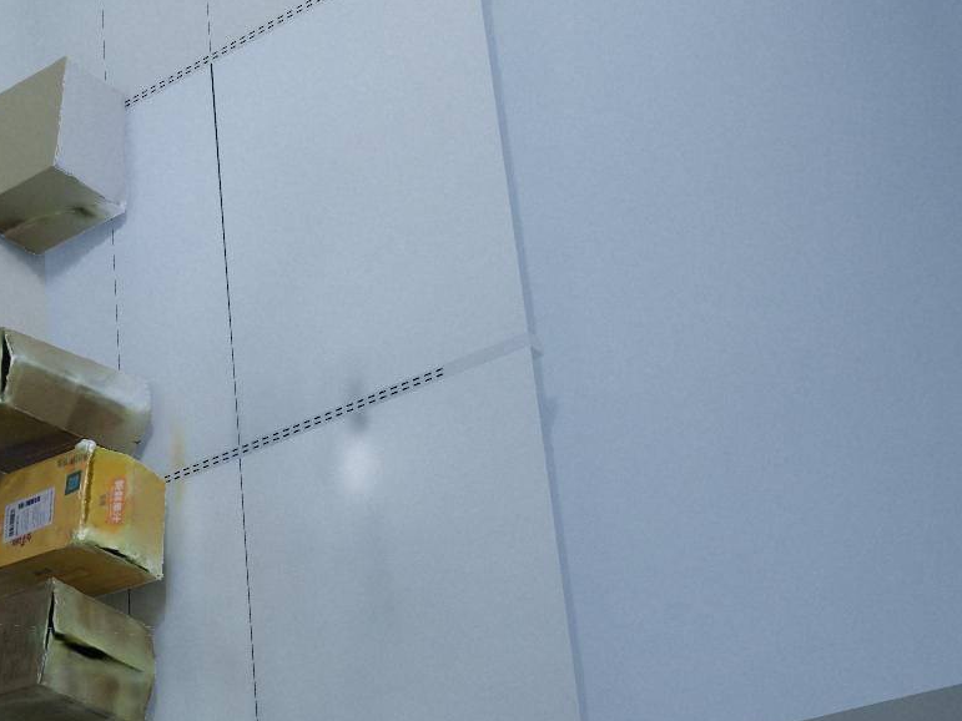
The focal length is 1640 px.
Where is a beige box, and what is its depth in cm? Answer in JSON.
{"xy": [66, 160], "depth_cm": 331.1}
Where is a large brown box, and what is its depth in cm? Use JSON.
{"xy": [38, 414], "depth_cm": 304.5}
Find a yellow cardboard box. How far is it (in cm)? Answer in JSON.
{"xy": [119, 512], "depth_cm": 299.7}
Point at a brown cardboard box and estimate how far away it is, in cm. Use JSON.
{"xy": [13, 667], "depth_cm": 290.4}
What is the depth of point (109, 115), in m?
3.473
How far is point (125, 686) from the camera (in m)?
3.005
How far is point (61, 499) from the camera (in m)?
2.994
